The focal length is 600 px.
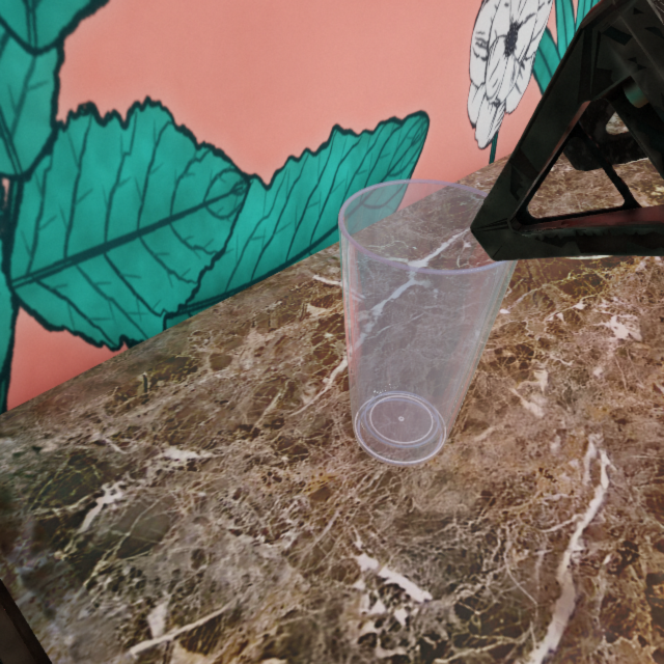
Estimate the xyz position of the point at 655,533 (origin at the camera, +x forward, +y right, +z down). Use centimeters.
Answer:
(30.8, 16.7, 10.4)

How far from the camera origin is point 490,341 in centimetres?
42.2

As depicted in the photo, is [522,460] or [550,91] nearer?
[550,91]

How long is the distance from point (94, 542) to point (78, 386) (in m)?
0.12

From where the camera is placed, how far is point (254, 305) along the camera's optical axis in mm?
447

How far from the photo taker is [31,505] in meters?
0.31

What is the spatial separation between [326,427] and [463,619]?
5.08 inches

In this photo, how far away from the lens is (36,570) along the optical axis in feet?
0.93

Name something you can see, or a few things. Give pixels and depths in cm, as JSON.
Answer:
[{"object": "tall pale blue glass", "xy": [420, 339], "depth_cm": 26.0}]

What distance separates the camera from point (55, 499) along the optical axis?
31.4cm

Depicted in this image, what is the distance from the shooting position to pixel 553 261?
1.655ft

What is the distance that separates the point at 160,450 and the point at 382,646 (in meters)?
0.16

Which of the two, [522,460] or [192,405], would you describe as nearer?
[522,460]

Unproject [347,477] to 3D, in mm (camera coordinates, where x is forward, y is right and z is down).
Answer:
(329, 8, 80)

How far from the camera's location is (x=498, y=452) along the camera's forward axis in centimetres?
34.6

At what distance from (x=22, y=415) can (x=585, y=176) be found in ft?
1.89

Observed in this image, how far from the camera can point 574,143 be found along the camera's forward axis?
0.833 ft
